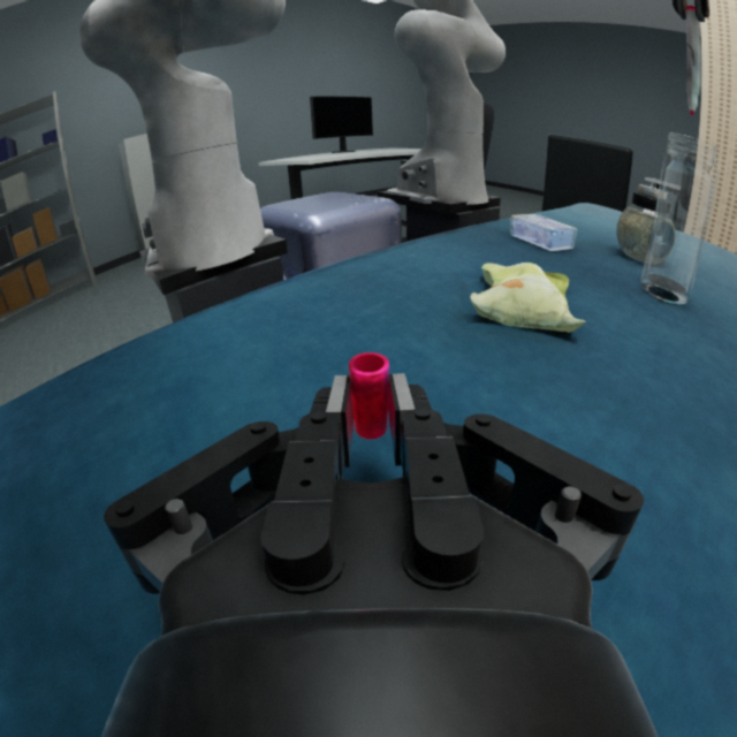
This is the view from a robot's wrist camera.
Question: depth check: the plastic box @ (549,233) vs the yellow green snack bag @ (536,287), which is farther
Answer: The plastic box.

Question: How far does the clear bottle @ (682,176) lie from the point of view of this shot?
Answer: 0.257 m.

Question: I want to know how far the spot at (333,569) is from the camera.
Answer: 0.061 m.

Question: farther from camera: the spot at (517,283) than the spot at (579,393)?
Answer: Yes.

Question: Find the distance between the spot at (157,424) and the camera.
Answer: 0.210 m.

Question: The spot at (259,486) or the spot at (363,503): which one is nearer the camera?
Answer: The spot at (363,503).

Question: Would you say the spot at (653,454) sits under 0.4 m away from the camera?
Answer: Yes.

